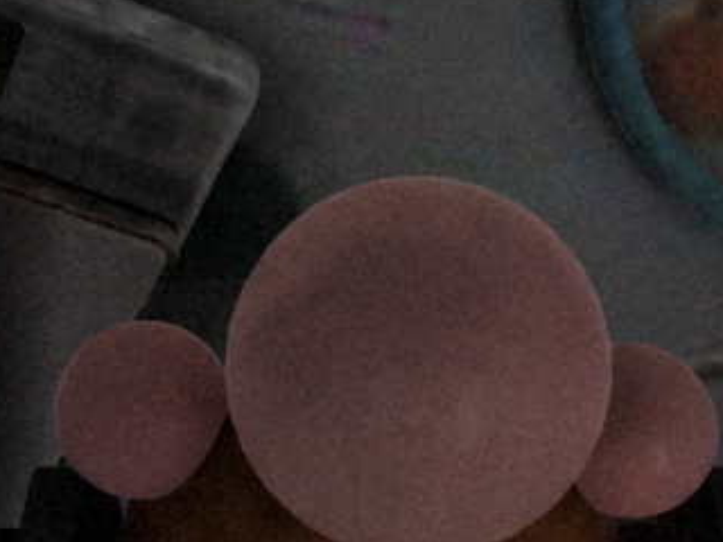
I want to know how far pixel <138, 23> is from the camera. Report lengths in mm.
153mm.

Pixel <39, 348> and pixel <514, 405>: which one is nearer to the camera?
Pixel <514, 405>.

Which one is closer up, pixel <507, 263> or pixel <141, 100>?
Pixel <507, 263>.

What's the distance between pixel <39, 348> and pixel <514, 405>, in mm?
115mm.

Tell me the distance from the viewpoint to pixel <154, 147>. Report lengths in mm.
164mm.

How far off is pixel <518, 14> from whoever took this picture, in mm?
161mm.

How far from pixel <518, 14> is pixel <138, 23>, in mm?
50mm.

